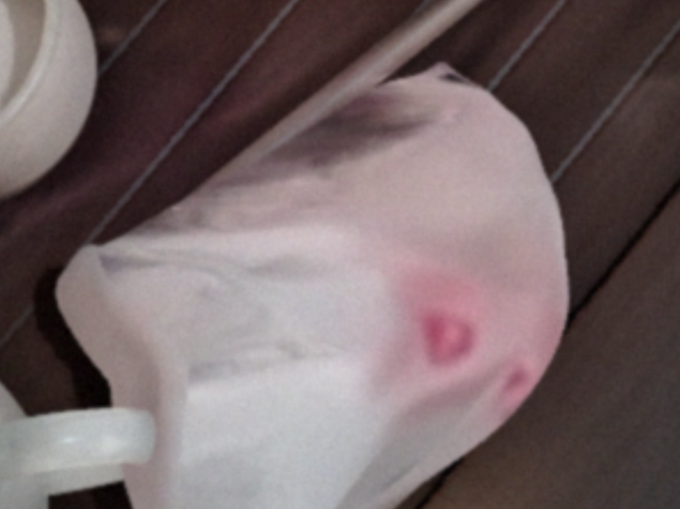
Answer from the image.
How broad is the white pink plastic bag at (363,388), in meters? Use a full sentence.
The breadth of the white pink plastic bag at (363,388) is about 0.109 m.
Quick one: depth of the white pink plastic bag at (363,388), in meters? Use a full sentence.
The estimated depth of the white pink plastic bag at (363,388) from the camera is 0.359 m.
